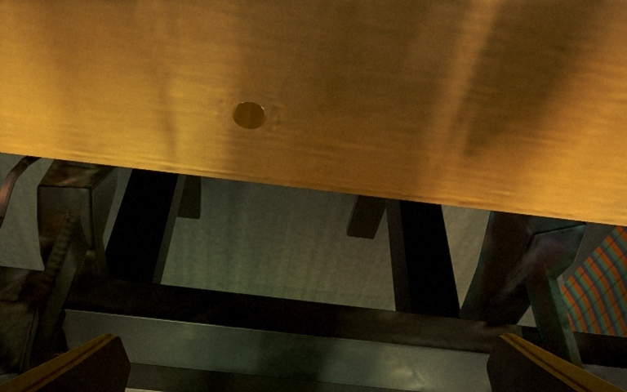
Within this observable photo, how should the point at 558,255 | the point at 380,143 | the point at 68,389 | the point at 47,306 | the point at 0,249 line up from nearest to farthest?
1. the point at 68,389
2. the point at 380,143
3. the point at 47,306
4. the point at 558,255
5. the point at 0,249

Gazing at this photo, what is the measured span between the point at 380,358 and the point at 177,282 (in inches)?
59.72

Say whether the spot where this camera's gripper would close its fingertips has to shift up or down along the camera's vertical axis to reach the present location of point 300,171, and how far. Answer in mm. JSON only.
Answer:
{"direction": "up", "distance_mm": 37}

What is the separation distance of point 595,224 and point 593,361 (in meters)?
1.347

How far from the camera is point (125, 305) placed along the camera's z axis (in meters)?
0.252

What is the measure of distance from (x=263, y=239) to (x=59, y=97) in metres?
1.425

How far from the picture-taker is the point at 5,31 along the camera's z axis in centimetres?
12.7

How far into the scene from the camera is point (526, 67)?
5.20 inches

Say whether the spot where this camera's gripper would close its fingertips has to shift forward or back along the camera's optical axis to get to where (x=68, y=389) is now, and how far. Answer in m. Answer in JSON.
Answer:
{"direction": "back", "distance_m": 0.026}

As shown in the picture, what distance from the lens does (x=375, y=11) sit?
0.122 m

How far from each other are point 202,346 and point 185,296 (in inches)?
1.04

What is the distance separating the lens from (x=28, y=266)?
1666mm

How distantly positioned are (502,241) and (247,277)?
1.425 m

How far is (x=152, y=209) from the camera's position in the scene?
82.6 cm

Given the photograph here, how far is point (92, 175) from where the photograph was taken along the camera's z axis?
26.2 centimetres

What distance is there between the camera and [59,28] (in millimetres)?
127

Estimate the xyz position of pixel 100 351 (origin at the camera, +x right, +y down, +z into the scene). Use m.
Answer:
(-0.038, 0.027, 0.101)

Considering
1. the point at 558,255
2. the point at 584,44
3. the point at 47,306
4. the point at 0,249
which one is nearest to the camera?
the point at 584,44

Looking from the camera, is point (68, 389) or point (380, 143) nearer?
point (68, 389)

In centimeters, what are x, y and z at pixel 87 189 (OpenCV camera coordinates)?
(-10.0, -0.3, 25.4)

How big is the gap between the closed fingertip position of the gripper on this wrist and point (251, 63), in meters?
0.065

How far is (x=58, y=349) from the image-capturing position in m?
0.272

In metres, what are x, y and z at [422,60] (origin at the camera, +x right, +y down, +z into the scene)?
(0.025, -0.031, 0.131)

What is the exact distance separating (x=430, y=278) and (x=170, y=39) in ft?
2.415

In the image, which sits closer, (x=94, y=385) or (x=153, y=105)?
(x=94, y=385)

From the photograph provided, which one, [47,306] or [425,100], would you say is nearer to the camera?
[425,100]

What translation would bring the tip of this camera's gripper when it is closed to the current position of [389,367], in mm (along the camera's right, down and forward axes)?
(38, 53, 165)
